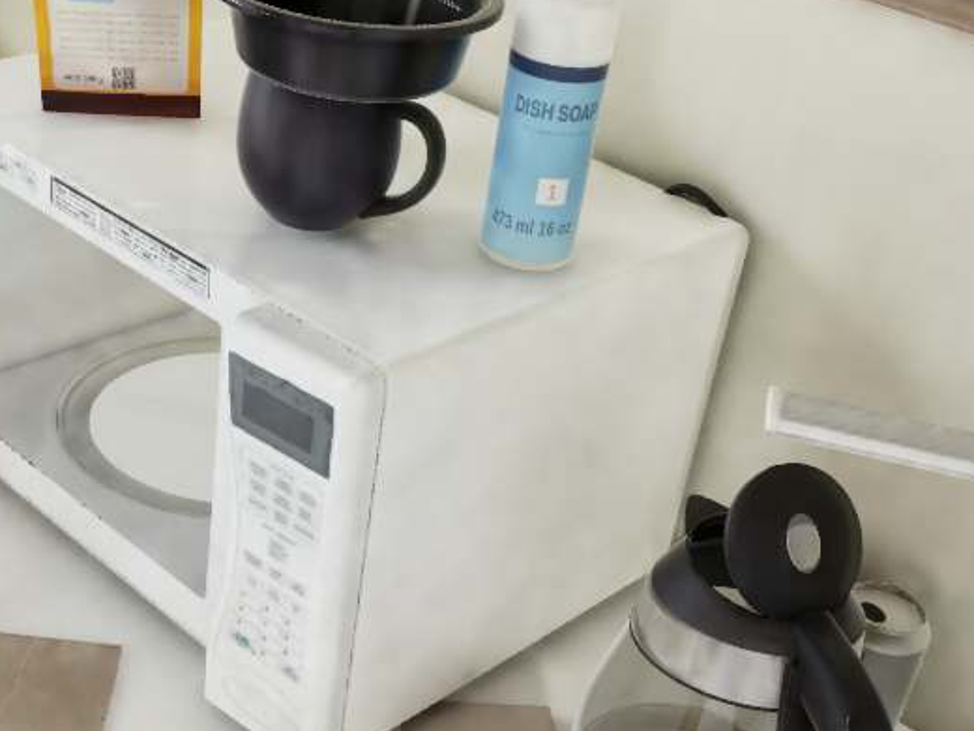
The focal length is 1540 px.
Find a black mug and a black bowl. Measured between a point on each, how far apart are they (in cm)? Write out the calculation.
Black mug: at (311, 177), depth ≈ 94.8 cm
Black bowl: at (343, 51), depth ≈ 86.5 cm
Offset in the image plane ≈ 6.0 cm
Depth offset = 94.8 − 86.5 = 8.3 cm
Distance = √(offset in the image plane² + depth offset²) = √(6.0² + 8.3²) = 10.2 cm
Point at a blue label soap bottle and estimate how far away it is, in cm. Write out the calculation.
Position in the image: (516, 223)
Opposite edges: (500, 115), (597, 131)
Size in pixels = √((597 − 500)² + (131 − 115)²) = 98 px
Actual size ≈ 6.0 cm
Depth = focal length × actual size / size in pixels = 1540 × 6.0 / 98 = 94.3 cm
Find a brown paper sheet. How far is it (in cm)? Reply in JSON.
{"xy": [34, 694], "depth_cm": 104.8}
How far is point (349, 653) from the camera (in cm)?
95.4
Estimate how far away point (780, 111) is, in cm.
105.3
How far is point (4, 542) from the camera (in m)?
1.191
